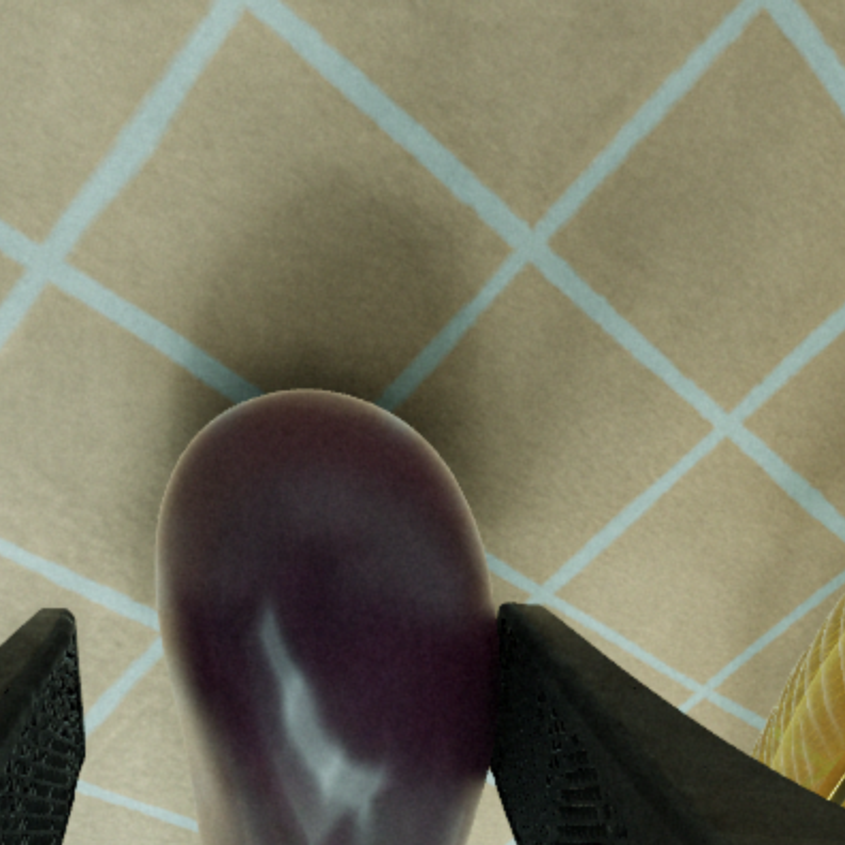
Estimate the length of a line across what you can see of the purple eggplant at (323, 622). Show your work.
Actual span: about 3.9 cm
Edges: (157, 622), (496, 622)
Span in pixels = 496 - 157 = 339 px
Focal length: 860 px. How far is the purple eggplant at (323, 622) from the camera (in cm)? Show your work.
Distance = focal length * actual span / span in pixels = 860 * 3.9 / 339 = 9.9 cm
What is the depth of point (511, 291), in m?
0.12
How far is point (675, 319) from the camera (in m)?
0.12
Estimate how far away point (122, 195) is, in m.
0.10
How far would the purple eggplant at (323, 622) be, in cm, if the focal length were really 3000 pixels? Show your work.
Distance = focal length * actual span / span in pixels = 3000 * 3.9 / 339 = 34.5 cm
